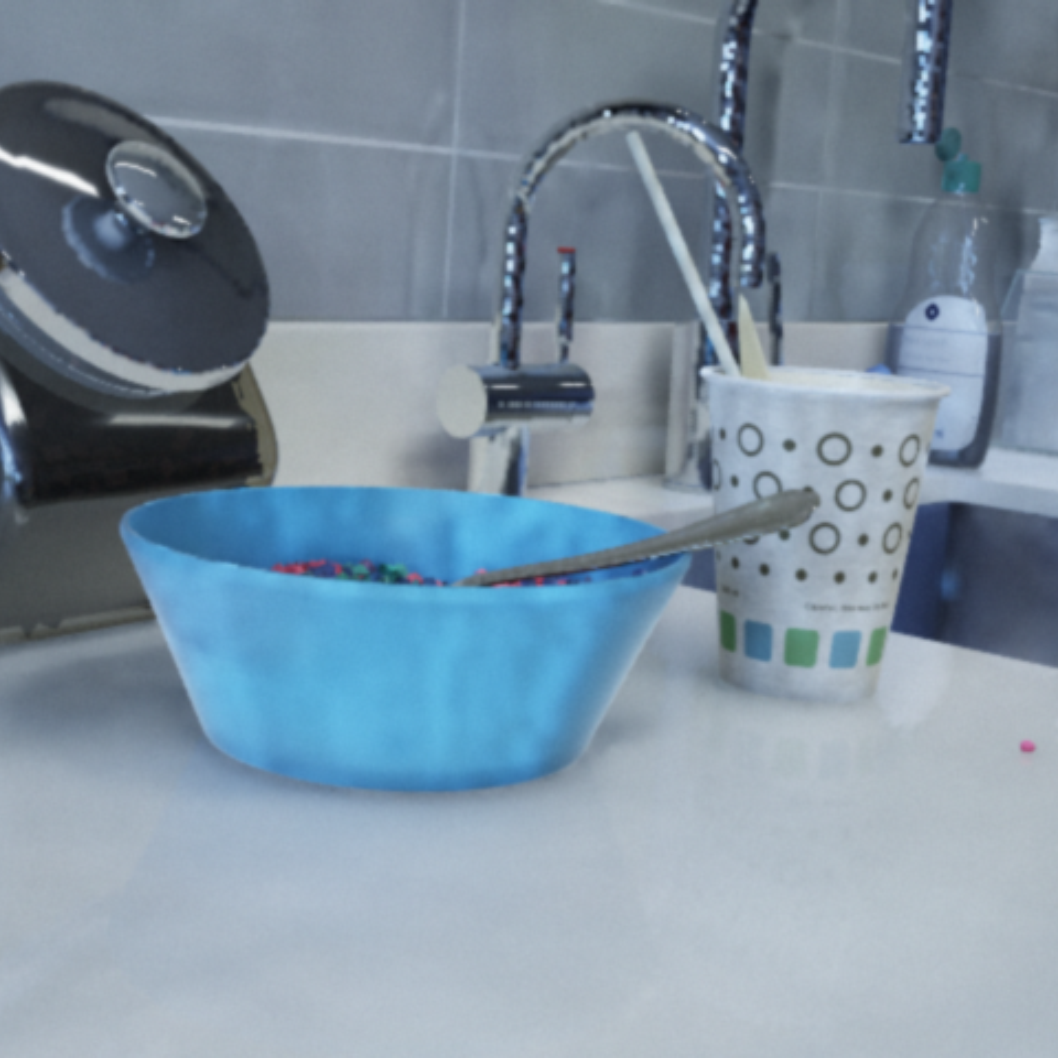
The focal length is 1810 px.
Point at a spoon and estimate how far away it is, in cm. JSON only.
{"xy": [750, 525], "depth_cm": 54.1}
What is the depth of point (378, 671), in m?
0.49
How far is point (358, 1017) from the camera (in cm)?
37.1
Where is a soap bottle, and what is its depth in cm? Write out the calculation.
Pixel: (968, 333)
Opposite edges: (933, 464), (960, 134)
Size in the image = sqrt((960 - 933)**2 + (464 - 134)**2) = 331 px
Actual size ~ 25.2 cm
Distance = focal length * actual size / size in the image = 1810 * 25.2 / 331 = 137.8 cm
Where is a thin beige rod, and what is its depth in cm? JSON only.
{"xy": [646, 164], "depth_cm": 68.0}
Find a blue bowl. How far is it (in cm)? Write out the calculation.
Pixel: (256, 691)
Opposite edges: (163, 630), (640, 648)
Size in the image = sqrt((640 - 163)**2 + (648 - 630)**2) = 477 px
Actual size ~ 13.8 cm
Distance = focal length * actual size / size in the image = 1810 * 13.8 / 477 = 52.4 cm
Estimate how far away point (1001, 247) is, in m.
1.58
